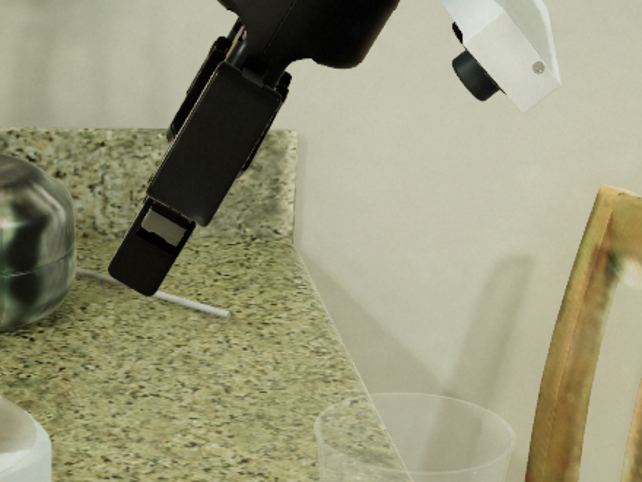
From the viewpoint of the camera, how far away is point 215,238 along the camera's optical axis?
6.822ft

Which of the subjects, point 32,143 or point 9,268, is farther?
point 32,143

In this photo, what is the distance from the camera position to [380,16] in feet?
2.787

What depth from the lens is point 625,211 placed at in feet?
6.598

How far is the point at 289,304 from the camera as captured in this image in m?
1.916

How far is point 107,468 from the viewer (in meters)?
1.572

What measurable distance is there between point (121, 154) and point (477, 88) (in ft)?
4.046

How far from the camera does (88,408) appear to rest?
1.675 meters

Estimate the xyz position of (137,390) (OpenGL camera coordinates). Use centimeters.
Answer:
(-14.6, -11.9, -171.3)

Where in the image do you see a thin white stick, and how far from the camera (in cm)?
(196,304), 188.8 cm

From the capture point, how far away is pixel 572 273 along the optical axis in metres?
2.057

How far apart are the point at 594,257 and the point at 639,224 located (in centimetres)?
6.1

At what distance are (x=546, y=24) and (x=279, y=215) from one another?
1.200m

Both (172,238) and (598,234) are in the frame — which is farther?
(598,234)

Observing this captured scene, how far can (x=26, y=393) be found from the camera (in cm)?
169.6

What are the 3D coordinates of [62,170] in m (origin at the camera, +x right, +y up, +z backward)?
(-0.244, 0.067, -2.034)

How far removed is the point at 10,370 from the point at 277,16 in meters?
0.957

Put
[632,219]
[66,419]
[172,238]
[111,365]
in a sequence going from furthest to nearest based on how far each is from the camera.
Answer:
[632,219], [111,365], [66,419], [172,238]
